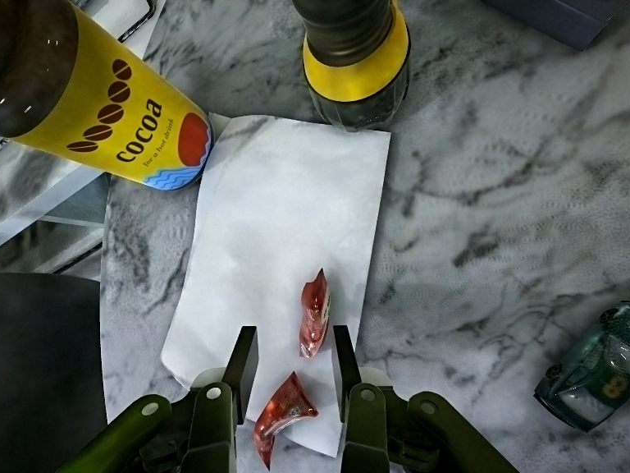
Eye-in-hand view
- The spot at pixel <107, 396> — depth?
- 24.5 centimetres
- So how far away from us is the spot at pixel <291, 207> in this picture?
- 21.1 centimetres
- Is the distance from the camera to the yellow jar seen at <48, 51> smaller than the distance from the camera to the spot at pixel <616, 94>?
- yes
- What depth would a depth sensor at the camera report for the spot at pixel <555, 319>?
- 16.6 centimetres
